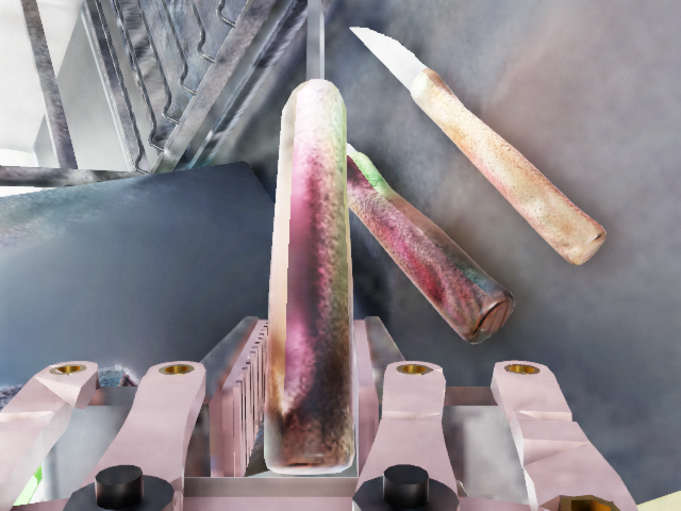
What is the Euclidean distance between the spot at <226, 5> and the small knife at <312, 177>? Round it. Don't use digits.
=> twenty-nine centimetres
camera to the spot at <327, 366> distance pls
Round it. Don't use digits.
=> sixteen centimetres
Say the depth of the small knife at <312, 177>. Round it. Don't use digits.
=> eighteen centimetres
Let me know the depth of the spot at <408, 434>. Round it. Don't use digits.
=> eight centimetres
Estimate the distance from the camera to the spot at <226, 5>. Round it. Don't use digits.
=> forty-two centimetres
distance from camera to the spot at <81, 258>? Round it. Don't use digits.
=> twenty-nine centimetres
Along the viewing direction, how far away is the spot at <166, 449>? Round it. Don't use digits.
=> eight centimetres
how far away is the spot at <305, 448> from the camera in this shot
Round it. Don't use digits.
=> fifteen centimetres
